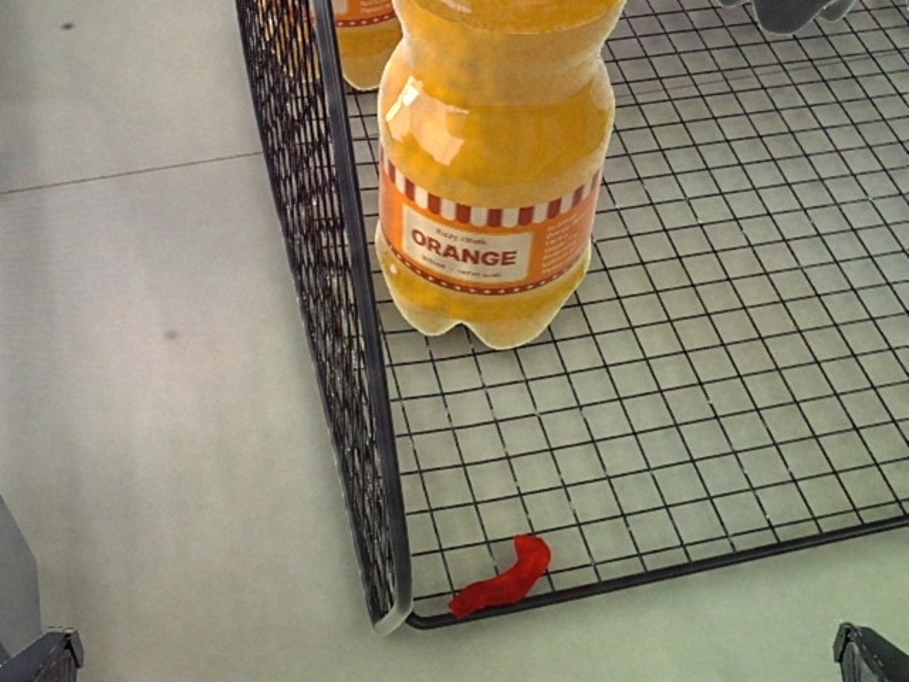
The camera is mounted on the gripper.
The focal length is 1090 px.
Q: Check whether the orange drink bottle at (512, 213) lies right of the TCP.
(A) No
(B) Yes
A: (B)
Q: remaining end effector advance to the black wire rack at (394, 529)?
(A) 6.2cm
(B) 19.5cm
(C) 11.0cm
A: (A)
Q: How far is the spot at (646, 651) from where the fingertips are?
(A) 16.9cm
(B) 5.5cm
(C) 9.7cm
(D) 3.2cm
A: (A)
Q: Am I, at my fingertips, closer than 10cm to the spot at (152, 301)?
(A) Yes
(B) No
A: (B)
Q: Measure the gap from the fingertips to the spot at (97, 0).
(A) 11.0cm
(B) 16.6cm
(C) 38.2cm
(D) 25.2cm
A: (C)
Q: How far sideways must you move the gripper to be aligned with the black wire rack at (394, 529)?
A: Left by 1.3cm
